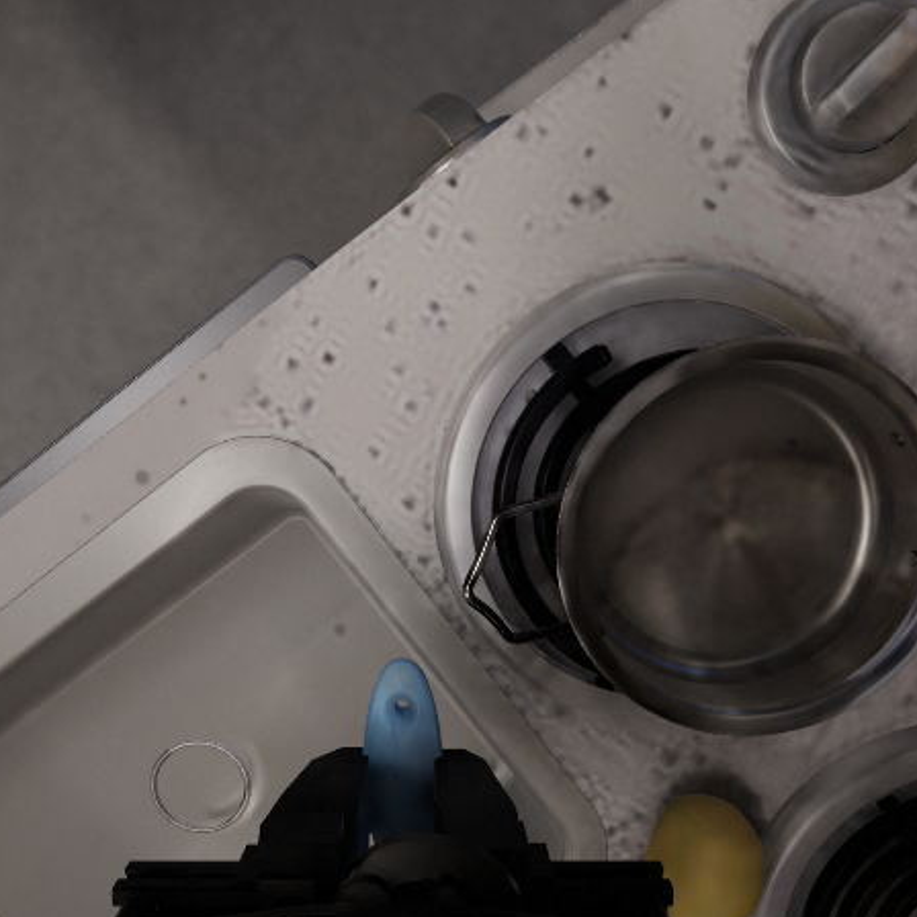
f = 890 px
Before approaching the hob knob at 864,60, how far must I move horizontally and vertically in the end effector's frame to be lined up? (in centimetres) right: 11.4, up: 17.3
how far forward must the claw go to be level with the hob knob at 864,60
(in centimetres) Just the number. 4.5
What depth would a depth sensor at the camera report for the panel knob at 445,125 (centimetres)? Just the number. 27.1
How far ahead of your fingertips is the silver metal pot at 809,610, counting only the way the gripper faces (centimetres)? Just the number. 5.1
